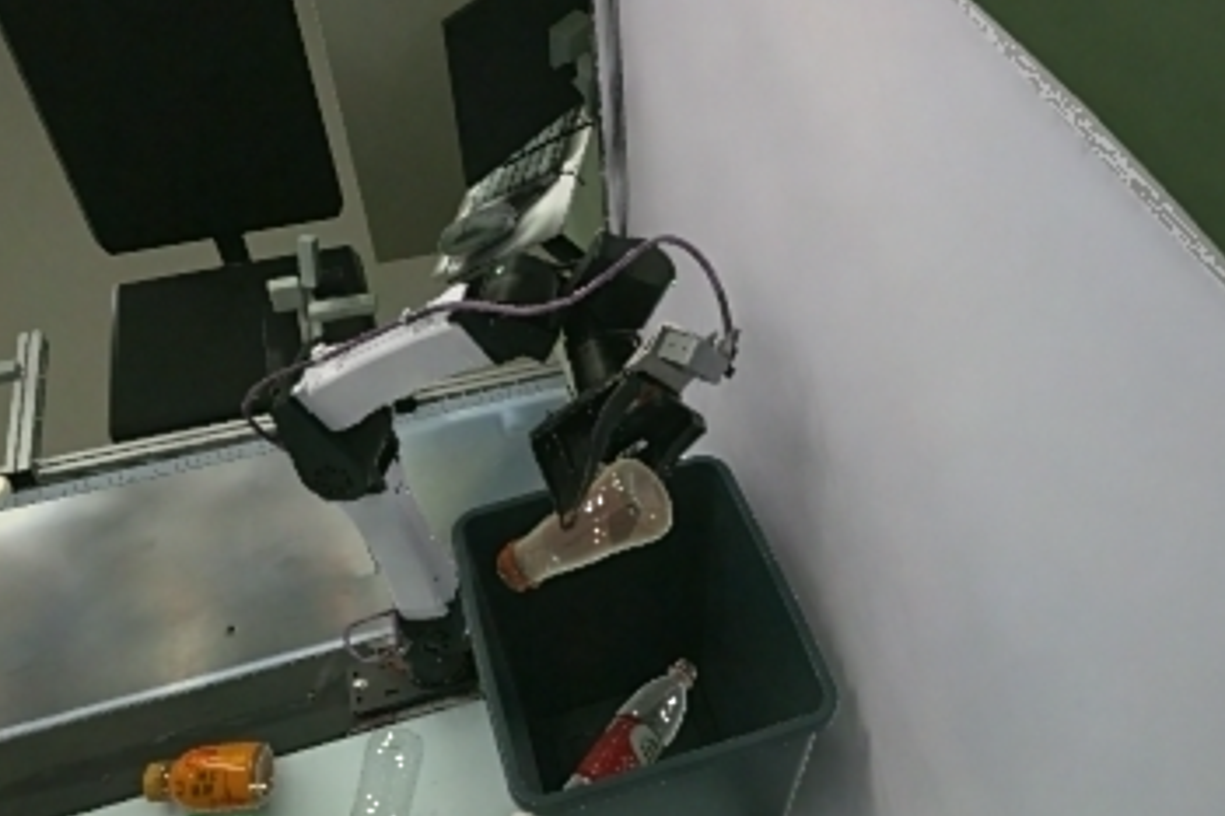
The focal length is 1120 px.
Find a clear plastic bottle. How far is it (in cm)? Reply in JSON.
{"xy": [635, 502], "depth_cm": 83.3}
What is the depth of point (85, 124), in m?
2.008
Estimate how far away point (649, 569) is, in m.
1.188
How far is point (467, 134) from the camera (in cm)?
114.7
